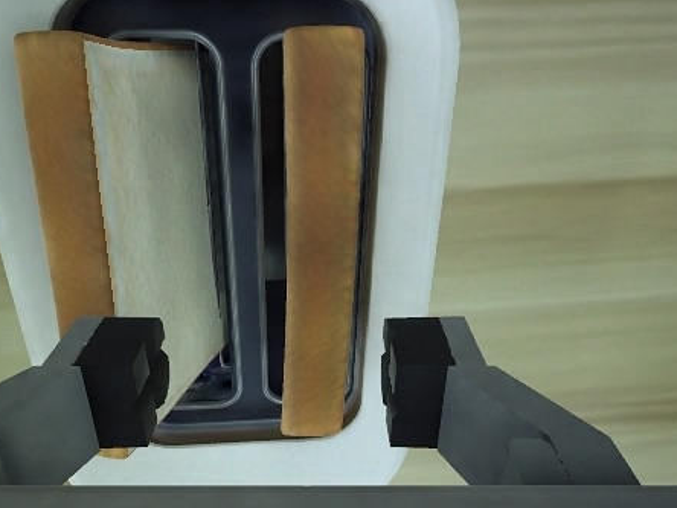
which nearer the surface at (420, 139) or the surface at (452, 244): The surface at (420, 139)
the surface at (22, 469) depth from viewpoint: 7.8 centimetres
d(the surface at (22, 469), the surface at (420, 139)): 12.2 centimetres
